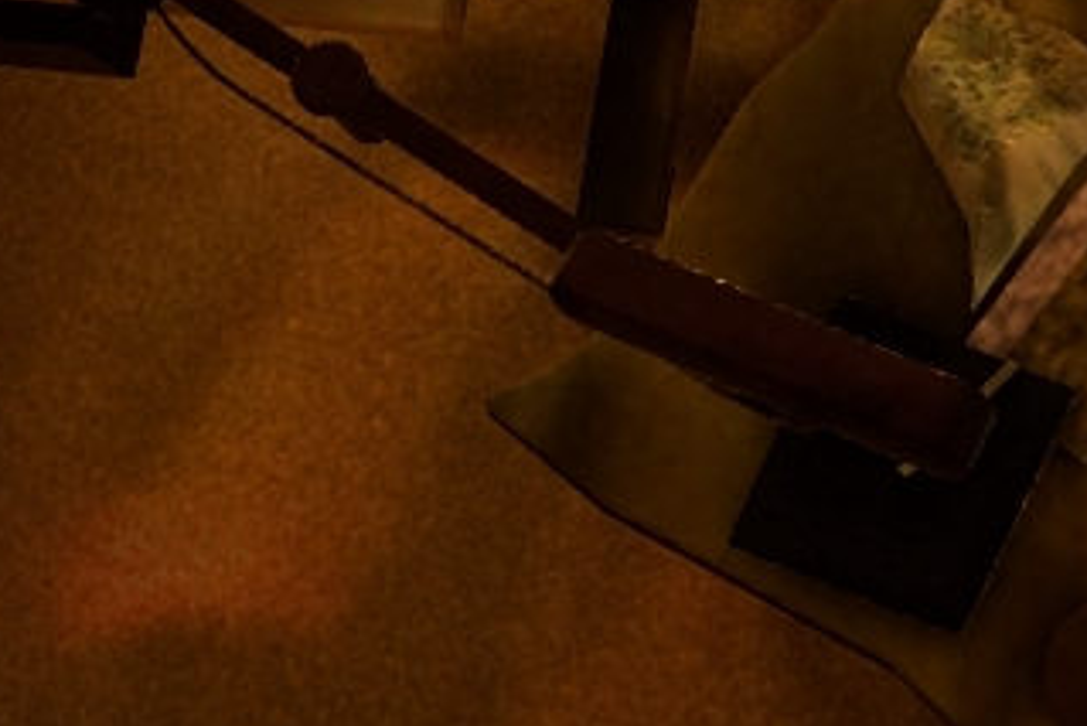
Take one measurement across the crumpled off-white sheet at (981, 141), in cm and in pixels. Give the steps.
Actual size ~ 11.8 cm
Edges: (902, 81), (1052, 195)
Size in pixels = sqrt((1052 - 902)**2 + (195 - 81)**2) = 188 px
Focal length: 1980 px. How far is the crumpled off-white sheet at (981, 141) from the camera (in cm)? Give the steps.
Depth = focal length * actual size / size in pixels = 1980 * 11.8 / 188 = 124.3 cm
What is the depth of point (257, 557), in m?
1.87
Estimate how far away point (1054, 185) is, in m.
1.21
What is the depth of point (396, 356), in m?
1.89
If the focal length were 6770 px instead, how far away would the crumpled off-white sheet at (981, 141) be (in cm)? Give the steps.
Depth = focal length * actual size / size in pixels = 6770 * 11.8 / 188 = 424.9 cm
